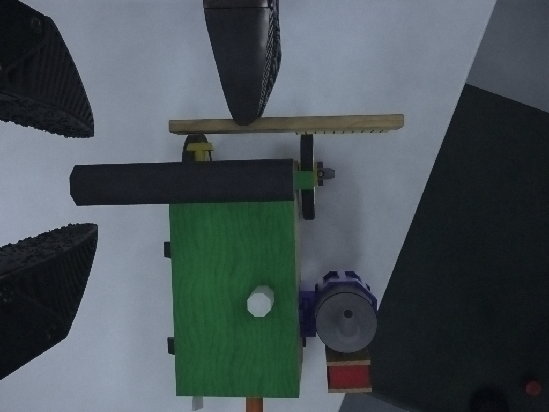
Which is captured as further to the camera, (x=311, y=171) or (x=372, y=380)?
(x=372, y=380)

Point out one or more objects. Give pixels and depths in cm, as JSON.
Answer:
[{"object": "lid", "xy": [213, 262], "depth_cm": 37.2}, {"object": "bee smoker", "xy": [336, 317], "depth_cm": 35.1}, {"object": "blue cage", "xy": [314, 295], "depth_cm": 39.4}, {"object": "handle", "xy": [127, 183], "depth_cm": 21.6}]

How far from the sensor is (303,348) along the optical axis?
49.4 cm

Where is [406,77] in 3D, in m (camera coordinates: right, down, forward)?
(0.123, -0.119, 0.472)

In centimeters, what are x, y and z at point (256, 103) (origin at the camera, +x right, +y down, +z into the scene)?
(-0.8, -4.7, 23.3)

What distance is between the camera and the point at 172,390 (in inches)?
20.01

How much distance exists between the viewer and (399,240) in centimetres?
48.0

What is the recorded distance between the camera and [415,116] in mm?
473

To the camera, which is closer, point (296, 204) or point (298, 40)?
point (296, 204)

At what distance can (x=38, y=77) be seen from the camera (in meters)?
0.142

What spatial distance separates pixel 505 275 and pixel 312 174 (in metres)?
0.685

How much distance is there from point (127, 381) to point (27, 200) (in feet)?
0.680

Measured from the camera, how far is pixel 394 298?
948mm

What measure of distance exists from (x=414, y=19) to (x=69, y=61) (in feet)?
1.256

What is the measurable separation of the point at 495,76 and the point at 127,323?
1065mm

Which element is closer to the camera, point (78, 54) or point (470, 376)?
point (78, 54)

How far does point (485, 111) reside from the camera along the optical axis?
36.01 inches

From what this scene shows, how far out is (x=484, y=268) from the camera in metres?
0.930
